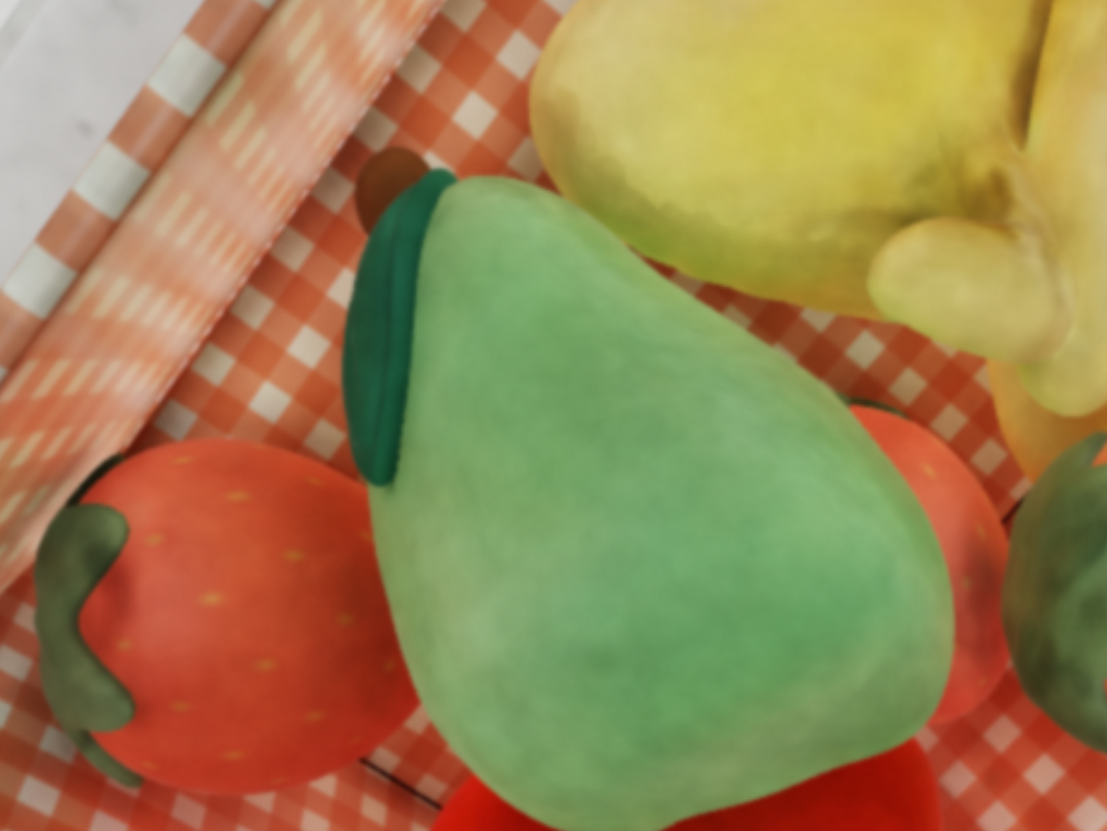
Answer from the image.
Prompt: Would the green toy seen at (499, 364) make it through a 40 mm-wide passage?
A: Yes
B: No
Response: B

Prompt: The green toy seen at (499, 364) is how far from the camera?
A: 566 mm
B: 139 mm
C: 1144 mm
D: 280 mm
Response: B

Prompt: Distance between the green toy seen at (499, 364) and the plush strawberry seen at (203, 574) please
A: 89 mm
B: 55 mm
C: 35 mm
D: 142 mm
Response: B

Prompt: Quick one: depth of the plush strawberry seen at (203, 574)?
A: 1055 mm
B: 315 mm
C: 172 mm
D: 577 mm
Response: C

